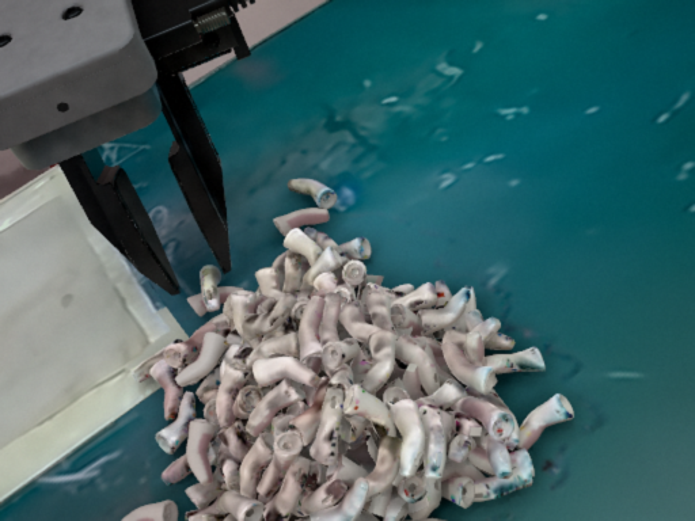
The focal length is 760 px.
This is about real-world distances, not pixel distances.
Query: Next, the distance between point 337,421 and point 19,486.
Result: 13.2cm.
Query: From the camera's point of view, is point 49,429 or point 337,421 farther away?
Result: Point 49,429.
Query: Point 420,379 vs point 122,380, which is nearer the lens?
Result: Point 420,379.
Query: Given point 19,486 and point 78,145, return the one closer to the camera.
Result: Point 78,145.
Query: How far is it from point 420,379 over to point 78,145?
Result: 12.9cm.
Query: depth of point 456,316
Result: 26.6cm.
Query: Measure the straight-line distance from point 456,316 to point 49,429.
Result: 15.8cm.
